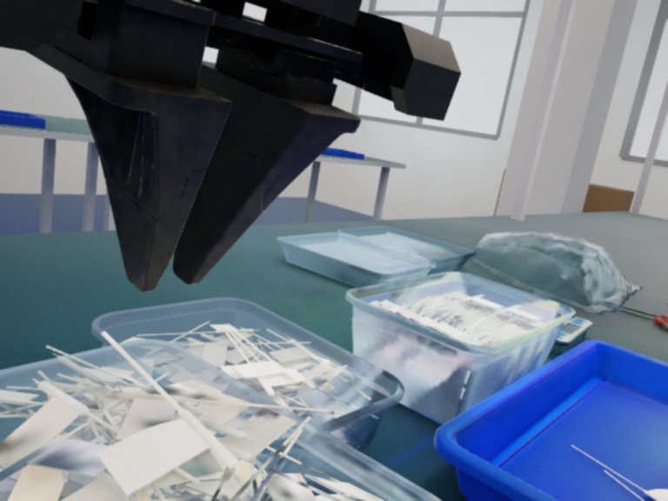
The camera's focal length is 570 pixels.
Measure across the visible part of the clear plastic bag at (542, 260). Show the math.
Physical size ≈ 25.1 cm
Opposite edges: (481, 240), (635, 292)
Size in the image = √((635 − 481)² + (292 − 240)²) = 163 px
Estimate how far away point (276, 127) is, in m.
0.169
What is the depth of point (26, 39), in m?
0.099
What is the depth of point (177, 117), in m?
0.131
